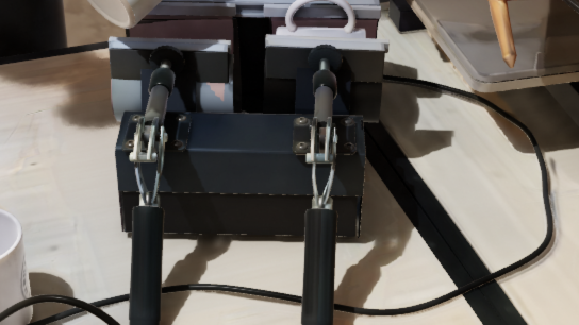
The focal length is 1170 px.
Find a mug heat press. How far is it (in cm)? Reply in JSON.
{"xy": [265, 132], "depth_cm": 112.8}
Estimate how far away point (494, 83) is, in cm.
120.6
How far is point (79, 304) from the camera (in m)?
0.870
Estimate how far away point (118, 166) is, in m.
1.115
